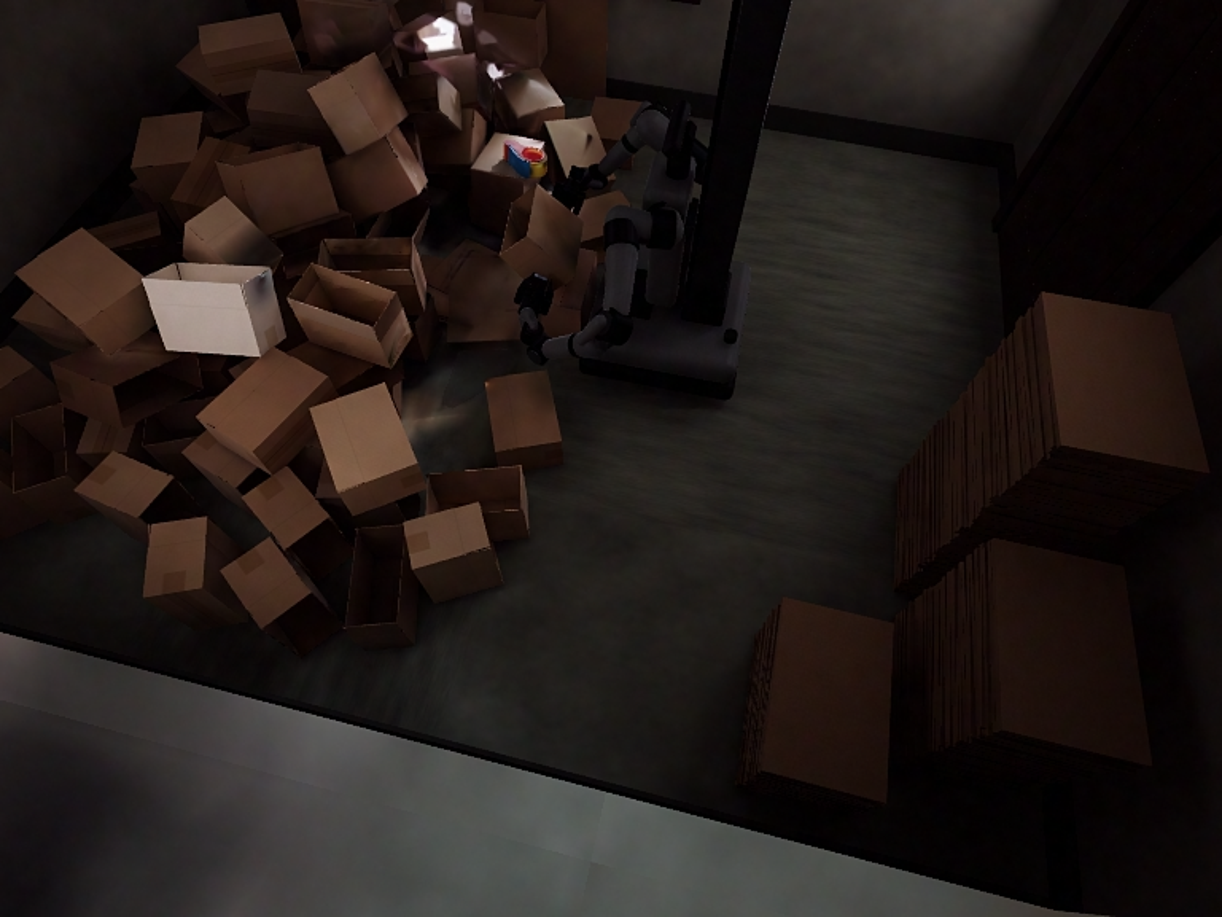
### Sanity check: how long is the carton seen at column 384, row 451 really? [m] Round it.
0.3 metres.

### how far away is the cardboard box seen at column 217, row 309 from the camera in this shot
[m] Round it.
1.7 metres.

### How wide must the gripper open to fit around the carton seen at column 384, row 451? [m] Round it.
0.2 metres.

### Distance of the cardboard box seen at column 217, row 309 relative to the carton seen at column 384, row 451? [m] Round it.
0.6 metres.

### What's the z-distance of the carton seen at column 384, row 451 from the camera? [m] Round it.
1.6 metres.

